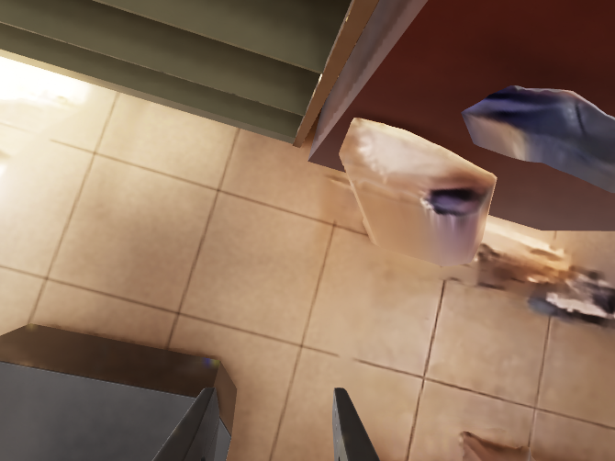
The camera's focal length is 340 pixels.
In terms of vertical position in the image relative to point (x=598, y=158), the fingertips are further down.
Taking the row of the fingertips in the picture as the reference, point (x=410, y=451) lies below it.
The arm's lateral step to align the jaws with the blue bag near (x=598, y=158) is 0.288 m to the right.
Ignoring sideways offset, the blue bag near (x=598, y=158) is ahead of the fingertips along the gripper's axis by 0.236 m.
